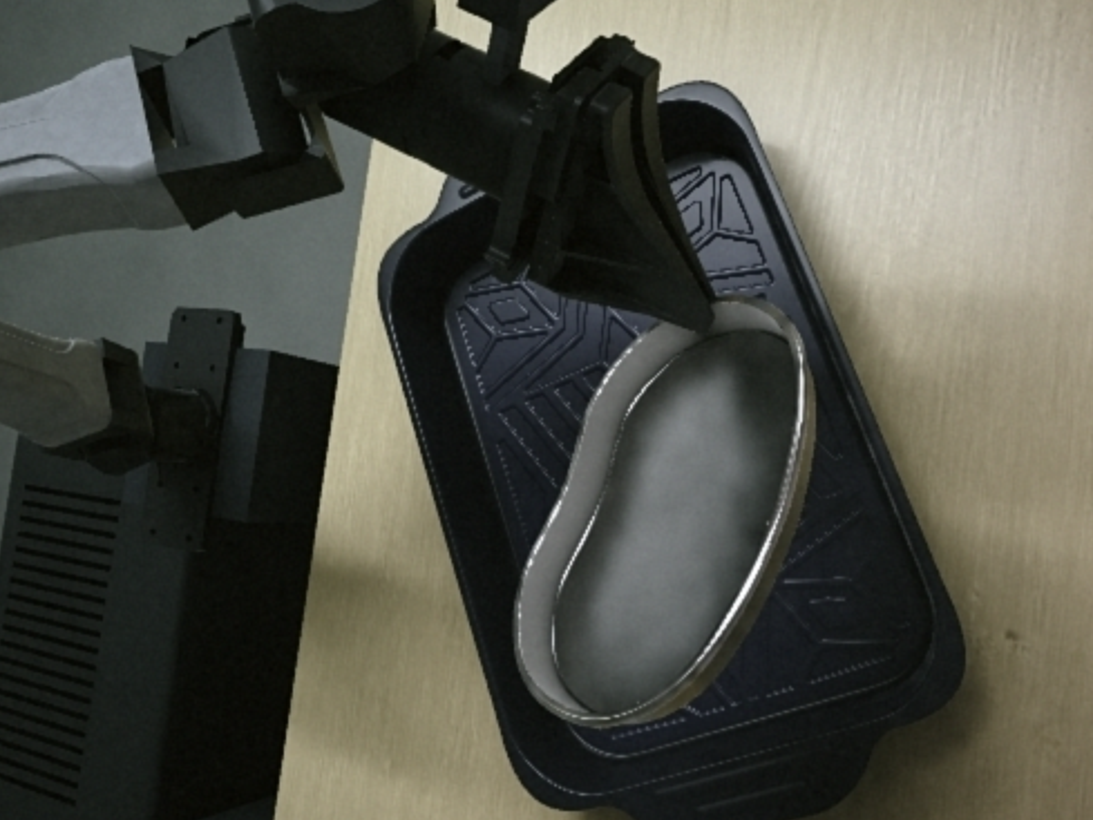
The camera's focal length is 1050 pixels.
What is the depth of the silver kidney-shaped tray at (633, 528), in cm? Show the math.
Real size ≈ 19.5 cm
Opposite edges: (589, 725), (758, 299)
Size in pixels = sqrt((758 - 589)^2 + (725 - 299)^2) = 458 px
Distance = focal length * real size / size in pixels = 1050 * 19.5 / 458 = 44.7 cm
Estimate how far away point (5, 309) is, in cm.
212.9
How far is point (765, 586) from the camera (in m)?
0.40
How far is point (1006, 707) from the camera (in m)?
0.58
